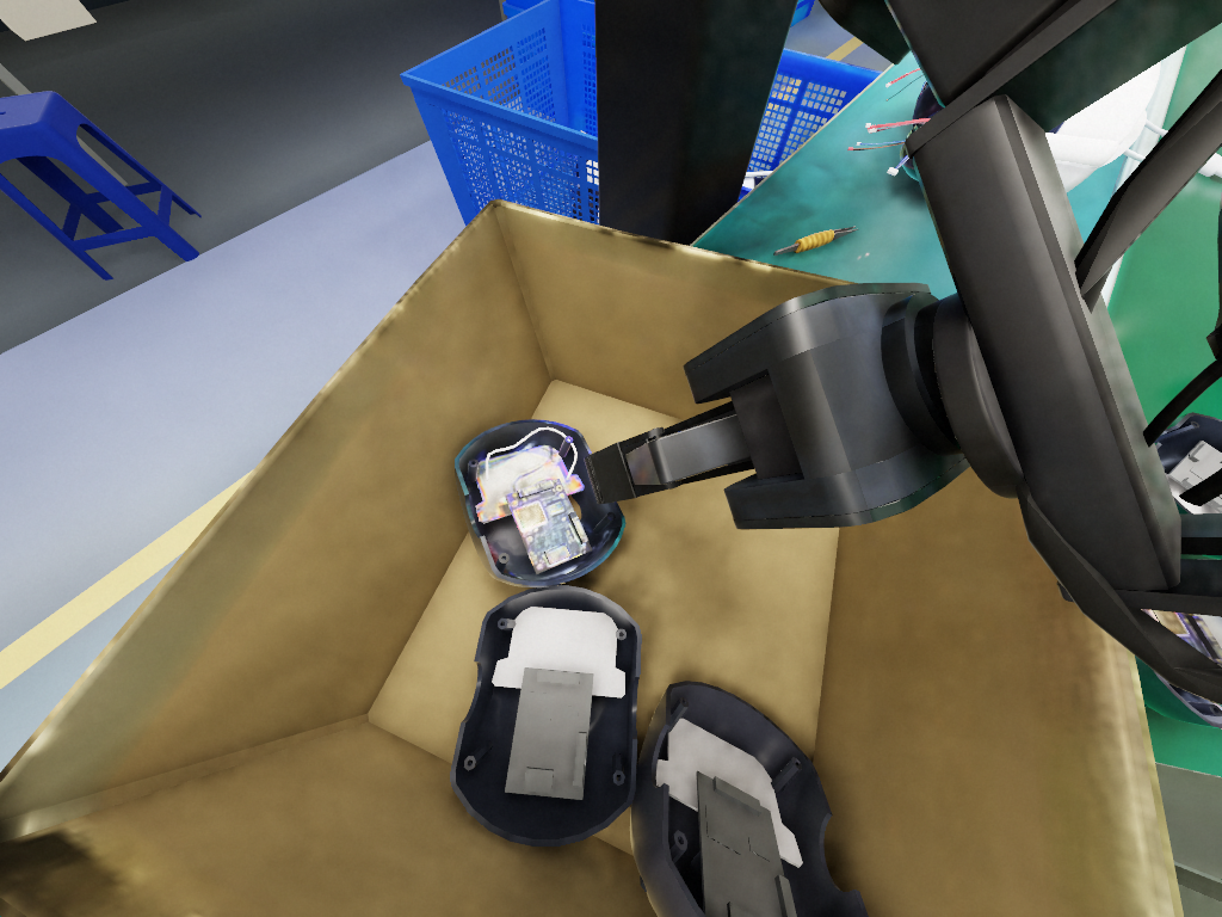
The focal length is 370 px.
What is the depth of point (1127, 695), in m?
0.101
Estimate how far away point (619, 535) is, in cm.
23.4
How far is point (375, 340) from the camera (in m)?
0.159
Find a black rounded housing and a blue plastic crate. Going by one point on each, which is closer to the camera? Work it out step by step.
Black rounded housing: at (550, 712), depth ≈ 19.6 cm
Blue plastic crate: at (432, 105), depth ≈ 91.7 cm
Comparison: 19.6 < 91.7
Closer to the camera: black rounded housing
